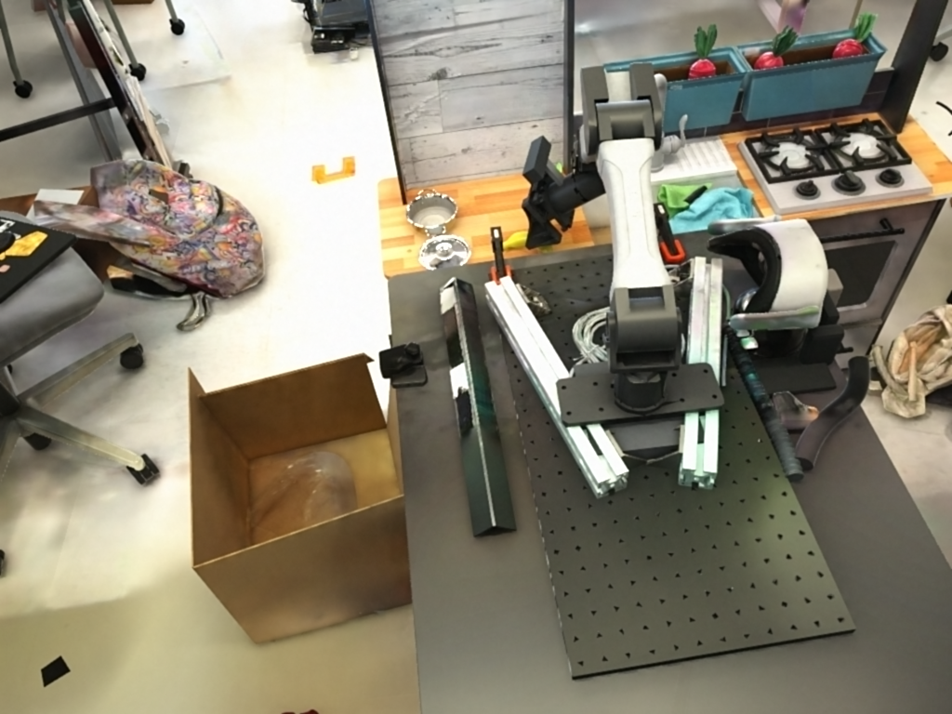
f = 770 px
the dark metal bar at (461, 302) aperture needed: 5 centimeters.
deeper of the carton at (296, 553) and the rucksack at (210, 221): The rucksack.
dist the dark metal bar at (461, 302) to the red radish at (706, 48): 77 centimeters.
viewer distance to the red radish at (706, 48): 147 centimeters.
